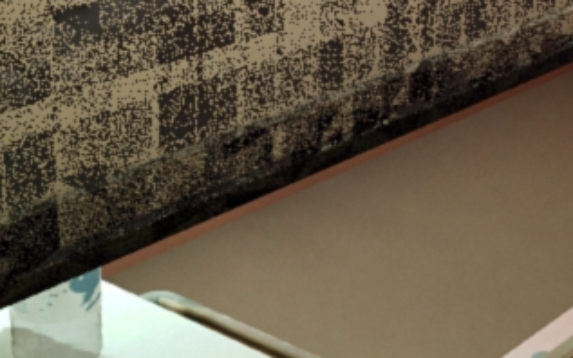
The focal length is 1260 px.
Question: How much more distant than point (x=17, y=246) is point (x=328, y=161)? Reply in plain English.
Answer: Point (x=328, y=161) is 99 millimeters farther back.

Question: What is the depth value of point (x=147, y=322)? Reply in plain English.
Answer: 942 millimeters from the camera.

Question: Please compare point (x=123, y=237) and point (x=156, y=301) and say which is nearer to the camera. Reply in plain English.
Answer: Point (x=123, y=237) is nearer.

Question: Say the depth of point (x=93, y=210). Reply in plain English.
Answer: It's about 357 millimeters away.

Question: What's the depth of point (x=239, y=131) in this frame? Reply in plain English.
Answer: Around 402 millimeters.

